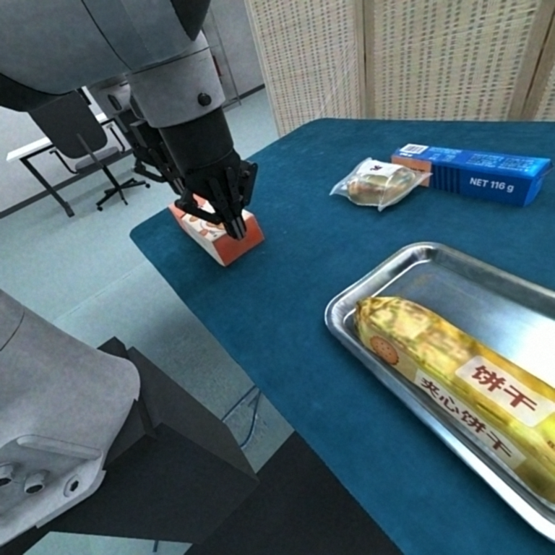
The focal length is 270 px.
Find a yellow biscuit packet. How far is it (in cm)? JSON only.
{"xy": [415, 345], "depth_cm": 23.0}
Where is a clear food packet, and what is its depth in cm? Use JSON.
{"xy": [389, 184], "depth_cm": 42.7}
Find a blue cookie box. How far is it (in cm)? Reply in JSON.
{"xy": [493, 179], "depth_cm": 38.4}
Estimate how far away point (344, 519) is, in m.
0.65
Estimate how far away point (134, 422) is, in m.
0.28
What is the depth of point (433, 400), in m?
0.24
